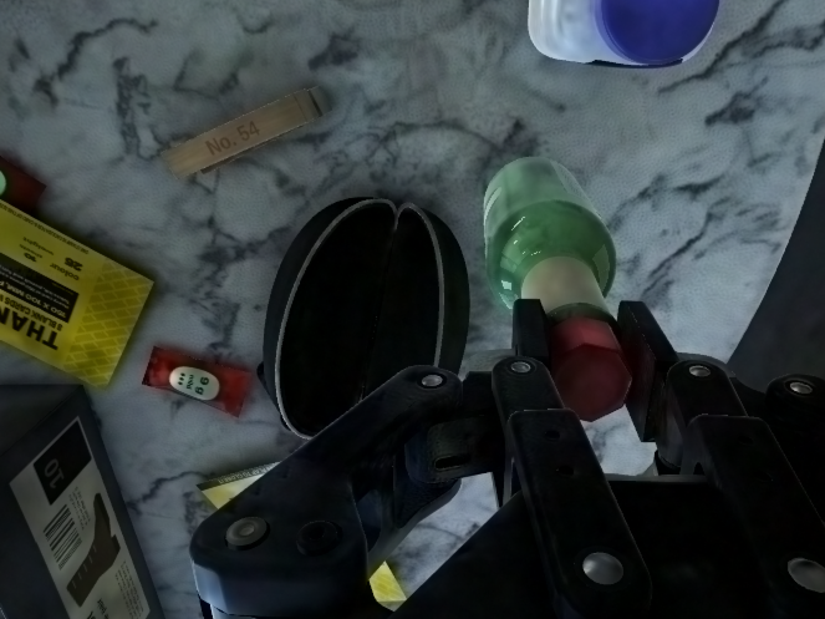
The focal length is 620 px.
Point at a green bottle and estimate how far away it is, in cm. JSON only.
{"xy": [561, 236], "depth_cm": 21.0}
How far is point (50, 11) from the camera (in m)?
0.324
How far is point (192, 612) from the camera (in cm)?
51.7
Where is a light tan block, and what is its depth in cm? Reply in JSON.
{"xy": [212, 150], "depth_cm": 30.6}
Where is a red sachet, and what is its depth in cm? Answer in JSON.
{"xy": [200, 378], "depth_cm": 41.1}
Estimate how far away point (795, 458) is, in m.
0.121
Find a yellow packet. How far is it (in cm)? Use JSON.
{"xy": [70, 309], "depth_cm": 39.1}
